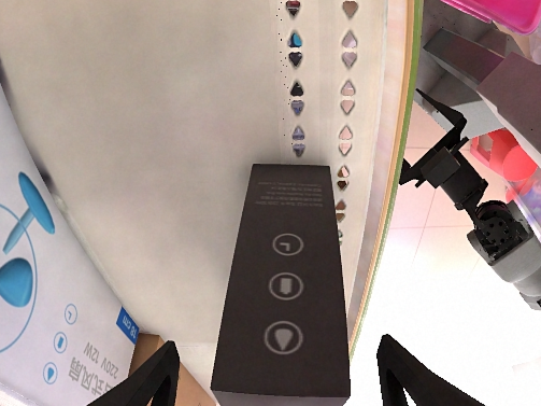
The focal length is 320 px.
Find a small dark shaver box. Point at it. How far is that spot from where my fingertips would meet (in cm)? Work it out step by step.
Where the fingertips would meet: at (277, 350), depth ≈ 13.2 cm
Small dark shaver box: at (273, 373), depth ≈ 9.3 cm
Forward = object depth - fingertip depth = 9.3 - 13.2 = -3.9 cm
Right of the fingertips ≈ -0.1 cm
Down from the fingertips ≈ -0.6 cm
Distance = sqrt(forward^2 + right^2 + down^2) = sqrt((-3.9)^2 + (-0.1)^2 + (-0.6)^2) = 3.9 cm
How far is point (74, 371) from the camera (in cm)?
20.0
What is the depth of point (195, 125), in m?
0.155
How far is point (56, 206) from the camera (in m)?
0.192
